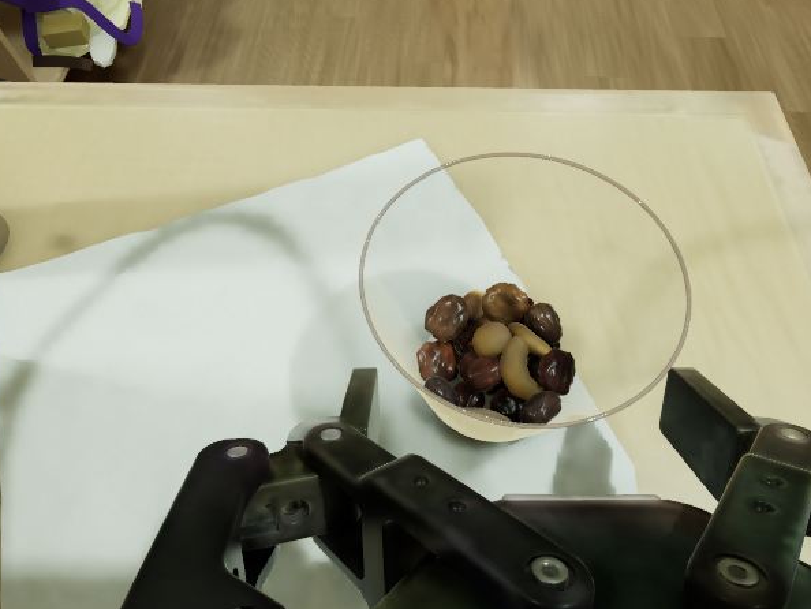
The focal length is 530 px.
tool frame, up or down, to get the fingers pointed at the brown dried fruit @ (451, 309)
Up.

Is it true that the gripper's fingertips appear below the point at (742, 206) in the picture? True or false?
True.

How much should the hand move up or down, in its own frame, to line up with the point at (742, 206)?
Up by 45 mm.

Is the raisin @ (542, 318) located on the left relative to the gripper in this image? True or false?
False.

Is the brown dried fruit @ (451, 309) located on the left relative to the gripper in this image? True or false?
True.

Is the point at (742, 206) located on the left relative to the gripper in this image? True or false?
False.

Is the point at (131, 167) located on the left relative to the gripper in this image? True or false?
True.

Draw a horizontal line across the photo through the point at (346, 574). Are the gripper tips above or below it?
Above.

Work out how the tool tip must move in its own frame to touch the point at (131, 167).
Left by 169 mm / up by 61 mm / forward by 111 mm.

